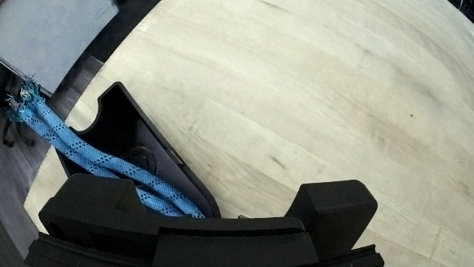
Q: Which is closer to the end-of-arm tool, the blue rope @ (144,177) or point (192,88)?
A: blue rope @ (144,177)
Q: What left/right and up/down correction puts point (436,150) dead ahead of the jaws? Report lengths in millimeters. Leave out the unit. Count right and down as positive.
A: 290, -15
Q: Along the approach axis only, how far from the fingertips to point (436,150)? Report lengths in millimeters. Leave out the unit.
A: 45
